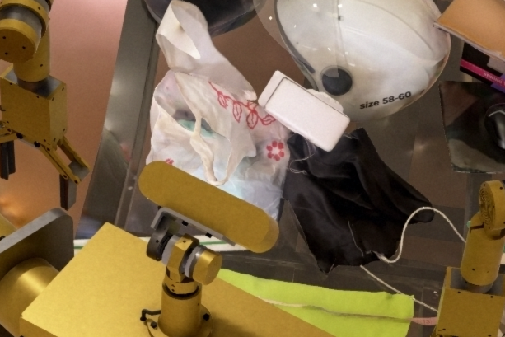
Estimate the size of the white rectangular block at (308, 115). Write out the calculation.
True size ≈ 13.8 cm
Edges: (265, 87), (340, 137)
Size in the image = √((340 − 265)² + (137 − 87)²) = 90 px
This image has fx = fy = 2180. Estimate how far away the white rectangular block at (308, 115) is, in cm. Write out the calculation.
Depth = focal length × true size / size in the image = 2180 × 13.8 / 90 = 334.3 cm
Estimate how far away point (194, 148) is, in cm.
309.8
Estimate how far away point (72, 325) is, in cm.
238.1
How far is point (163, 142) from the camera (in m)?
3.219
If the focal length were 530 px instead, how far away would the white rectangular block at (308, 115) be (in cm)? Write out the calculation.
Depth = focal length × true size / size in the image = 530 × 13.8 / 90 = 81.3 cm
